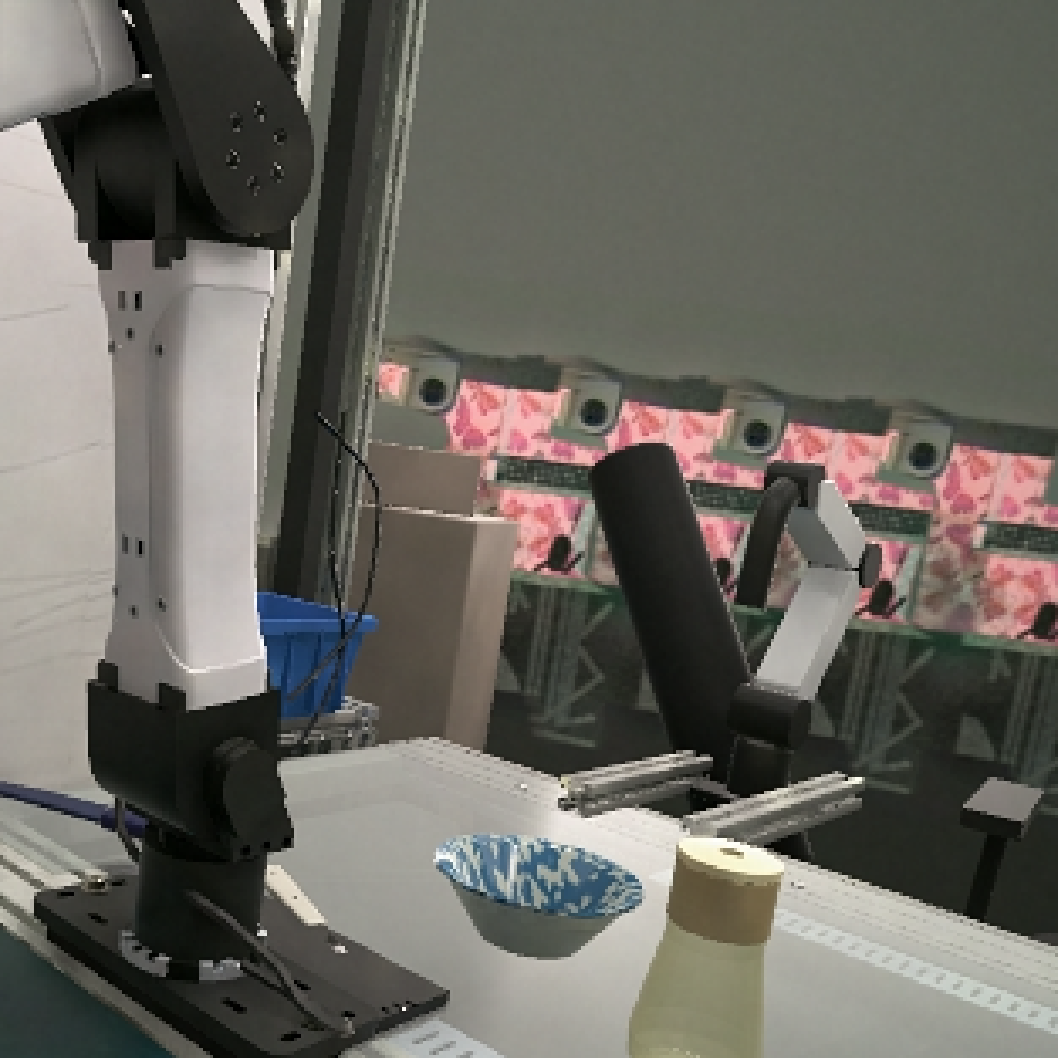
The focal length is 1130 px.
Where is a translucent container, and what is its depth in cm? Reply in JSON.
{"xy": [670, 1039], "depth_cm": 51.2}
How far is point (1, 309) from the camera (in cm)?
75.8
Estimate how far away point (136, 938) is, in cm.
54.8
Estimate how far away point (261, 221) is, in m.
0.45
